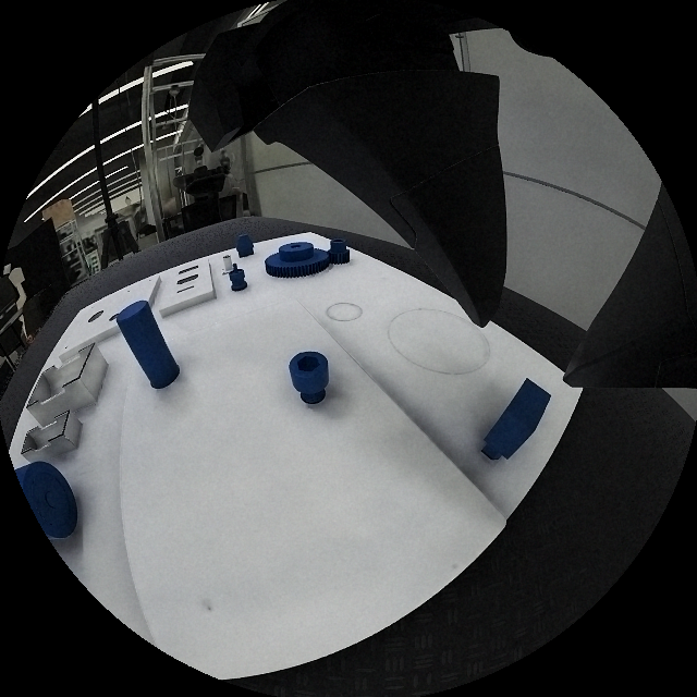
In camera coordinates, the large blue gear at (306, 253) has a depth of 0.207 m.
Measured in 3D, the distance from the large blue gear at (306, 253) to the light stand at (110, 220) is 0.799 m.
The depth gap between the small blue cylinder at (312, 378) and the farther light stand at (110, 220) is 0.352 m.
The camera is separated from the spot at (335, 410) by 0.081 m.
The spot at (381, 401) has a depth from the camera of 0.084 m.
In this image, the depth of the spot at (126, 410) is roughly 0.074 m.
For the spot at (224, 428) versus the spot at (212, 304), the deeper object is the spot at (212, 304).
